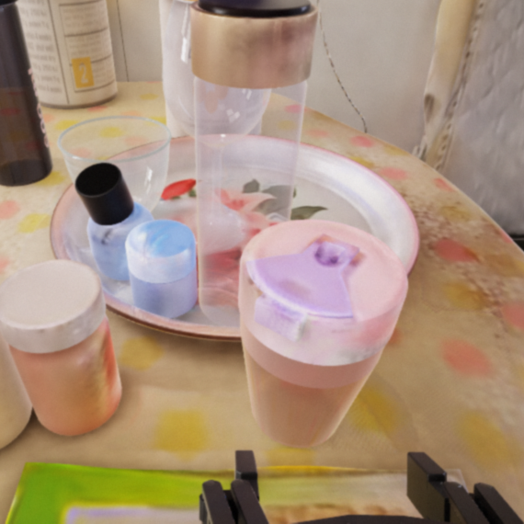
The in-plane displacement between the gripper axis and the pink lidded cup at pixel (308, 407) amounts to 0.1 centimeters to the left and 1.4 centimeters up.
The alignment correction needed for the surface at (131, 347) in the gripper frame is 10.7 centimeters to the left and 2.5 centimeters up.
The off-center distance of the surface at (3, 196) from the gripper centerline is 27.2 centimeters to the left.
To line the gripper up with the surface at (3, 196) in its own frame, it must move 15.2 centimeters up.
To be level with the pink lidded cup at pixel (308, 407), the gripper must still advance 4.0 centimeters.
